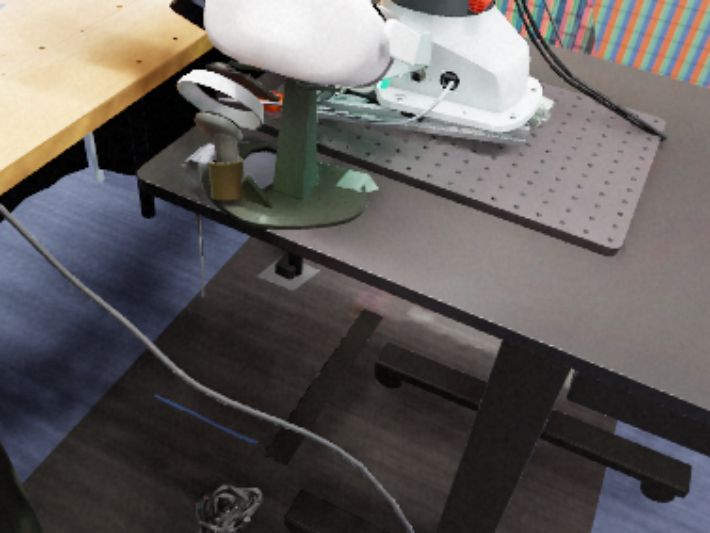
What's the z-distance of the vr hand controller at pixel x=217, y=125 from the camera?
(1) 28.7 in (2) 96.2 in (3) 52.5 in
1

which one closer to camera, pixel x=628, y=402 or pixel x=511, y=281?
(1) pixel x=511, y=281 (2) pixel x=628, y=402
1

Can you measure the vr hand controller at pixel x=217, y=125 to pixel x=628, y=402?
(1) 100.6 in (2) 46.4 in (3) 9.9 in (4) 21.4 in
4

